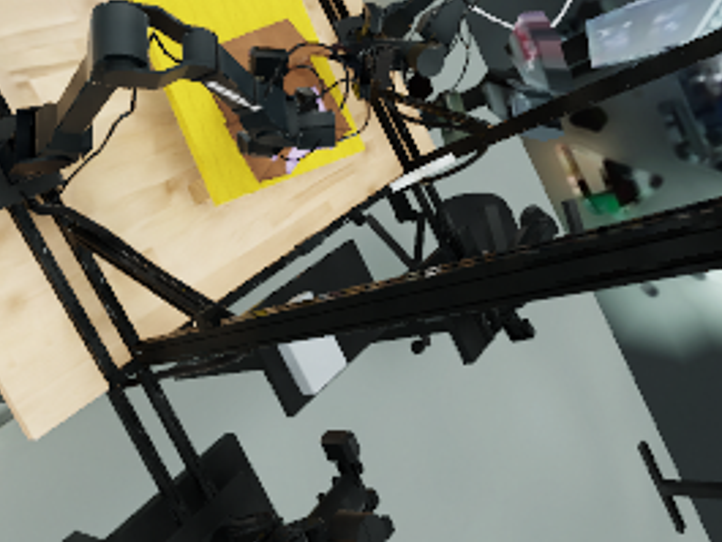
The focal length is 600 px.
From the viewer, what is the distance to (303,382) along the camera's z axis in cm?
117.5

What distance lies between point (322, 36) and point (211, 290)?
737mm

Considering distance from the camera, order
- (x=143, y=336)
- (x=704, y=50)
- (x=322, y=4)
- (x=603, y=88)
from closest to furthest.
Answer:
(x=143, y=336) < (x=704, y=50) < (x=603, y=88) < (x=322, y=4)

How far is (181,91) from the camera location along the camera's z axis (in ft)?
3.232

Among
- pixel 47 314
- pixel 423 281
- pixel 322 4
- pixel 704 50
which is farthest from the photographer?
pixel 322 4

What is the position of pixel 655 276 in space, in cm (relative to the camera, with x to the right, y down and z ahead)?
(19.2, 0.1, 41.4)

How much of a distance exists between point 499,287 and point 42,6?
0.920m

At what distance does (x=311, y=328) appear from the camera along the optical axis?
0.648 meters

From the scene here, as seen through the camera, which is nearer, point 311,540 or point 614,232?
point 614,232

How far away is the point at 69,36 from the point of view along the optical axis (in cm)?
96.4

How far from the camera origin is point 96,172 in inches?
37.78

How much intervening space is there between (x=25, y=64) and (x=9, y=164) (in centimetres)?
22.2

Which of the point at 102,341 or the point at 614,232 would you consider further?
the point at 102,341

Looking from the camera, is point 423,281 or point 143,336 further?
point 143,336

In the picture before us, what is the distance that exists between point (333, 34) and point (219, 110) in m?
0.565

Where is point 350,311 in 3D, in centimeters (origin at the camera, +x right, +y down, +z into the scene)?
(-1.4, 3.8, 60.1)

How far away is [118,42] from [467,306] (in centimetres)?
41.8

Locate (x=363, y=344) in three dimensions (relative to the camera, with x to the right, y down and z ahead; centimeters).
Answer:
(0.0, 15.7, 134.7)

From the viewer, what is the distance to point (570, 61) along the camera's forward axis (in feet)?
6.342

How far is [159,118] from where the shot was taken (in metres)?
1.063

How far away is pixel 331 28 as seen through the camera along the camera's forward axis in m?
1.464

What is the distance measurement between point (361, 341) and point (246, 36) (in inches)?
27.10

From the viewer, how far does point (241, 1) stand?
44.21 inches
